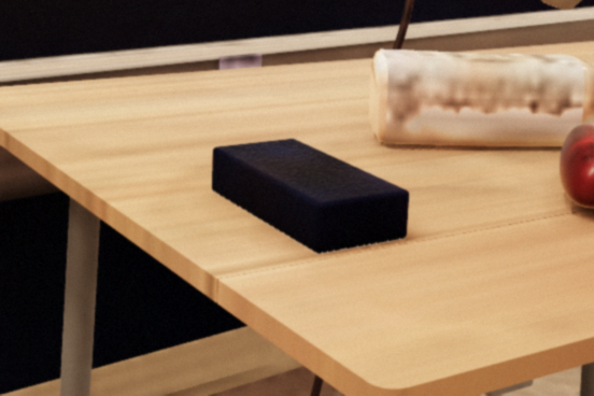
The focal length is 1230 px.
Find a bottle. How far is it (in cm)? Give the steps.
Pixel: (434, 105)
Edge pixels: (496, 146), (498, 53)
Apparent size = √((498 − 496)² + (146 − 53)²) = 93 px
True size ≈ 7.0 cm
Depth = focal length × true size / apparent size = 1230 × 7.0 / 93 = 92.6 cm
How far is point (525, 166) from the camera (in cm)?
84.7
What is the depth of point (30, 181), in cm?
111.3
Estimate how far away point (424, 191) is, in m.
0.775
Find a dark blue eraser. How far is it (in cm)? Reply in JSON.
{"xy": [270, 185], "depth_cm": 68.4}
